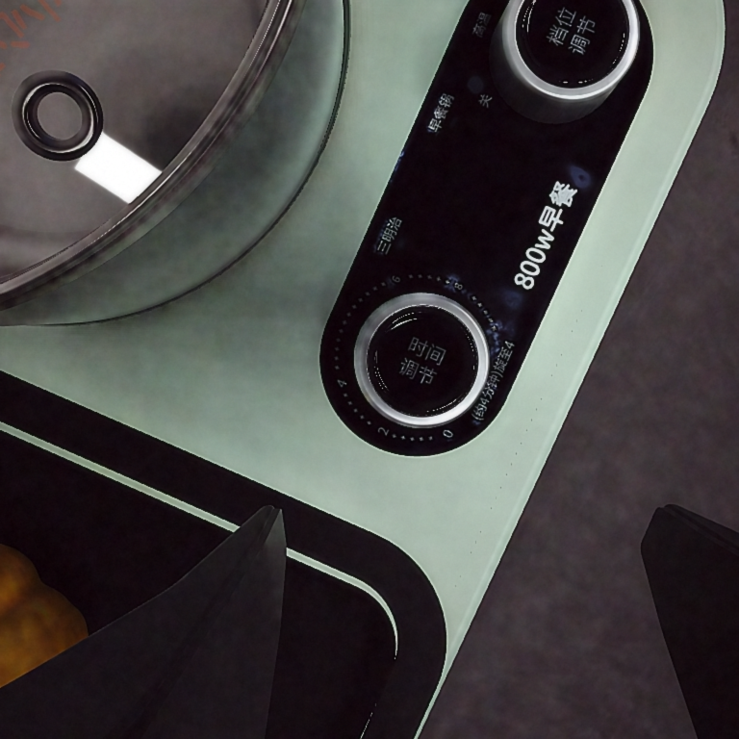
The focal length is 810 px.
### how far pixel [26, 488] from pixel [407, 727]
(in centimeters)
It comes to 12 centimetres.

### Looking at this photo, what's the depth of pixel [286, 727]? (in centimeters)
It's about 23 centimetres away.

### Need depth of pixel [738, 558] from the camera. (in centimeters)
I'd say 9 centimetres.

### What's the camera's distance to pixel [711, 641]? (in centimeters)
It's 10 centimetres away.

